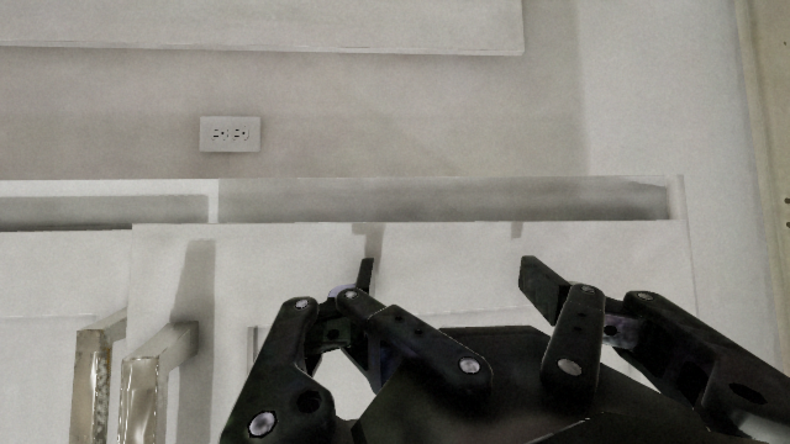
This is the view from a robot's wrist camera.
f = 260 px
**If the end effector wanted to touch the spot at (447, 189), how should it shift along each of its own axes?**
0.6 inches to the right, then 1.4 inches up, then 2.6 inches forward

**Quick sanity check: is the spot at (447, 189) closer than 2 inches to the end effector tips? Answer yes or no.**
No

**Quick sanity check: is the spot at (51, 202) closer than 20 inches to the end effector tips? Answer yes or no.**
Yes

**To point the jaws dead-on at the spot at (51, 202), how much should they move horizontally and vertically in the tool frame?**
11.6 inches to the left, then 1.1 inches up

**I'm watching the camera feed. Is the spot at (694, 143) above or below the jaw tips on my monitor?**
Above

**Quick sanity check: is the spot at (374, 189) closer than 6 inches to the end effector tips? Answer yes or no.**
Yes

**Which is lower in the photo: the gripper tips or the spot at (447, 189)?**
The gripper tips

